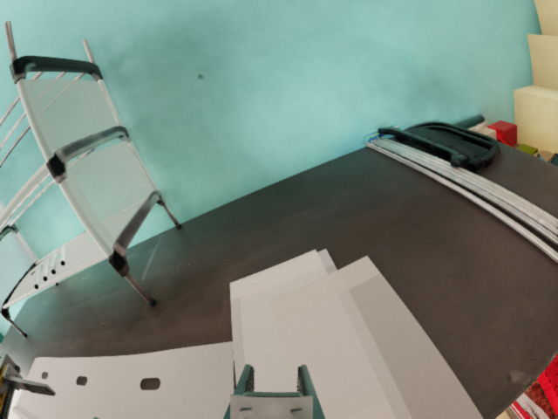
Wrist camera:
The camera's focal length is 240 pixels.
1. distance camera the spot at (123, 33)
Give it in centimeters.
roughly 38.3 cm
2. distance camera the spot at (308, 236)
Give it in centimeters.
roughly 39.0 cm
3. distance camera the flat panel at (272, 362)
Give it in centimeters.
roughly 22.0 cm
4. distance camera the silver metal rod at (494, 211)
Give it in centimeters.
roughly 25.0 cm
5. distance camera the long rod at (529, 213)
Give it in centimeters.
roughly 21.0 cm
